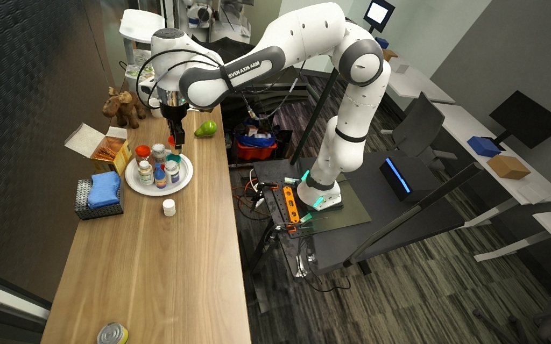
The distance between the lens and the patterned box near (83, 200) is 65.6 cm.
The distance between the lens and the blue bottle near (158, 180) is 77.0 cm.
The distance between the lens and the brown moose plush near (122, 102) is 83.2 cm.
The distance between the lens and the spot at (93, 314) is 55.1 cm.
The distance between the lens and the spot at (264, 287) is 164.4 cm.
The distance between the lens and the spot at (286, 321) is 158.7 cm.
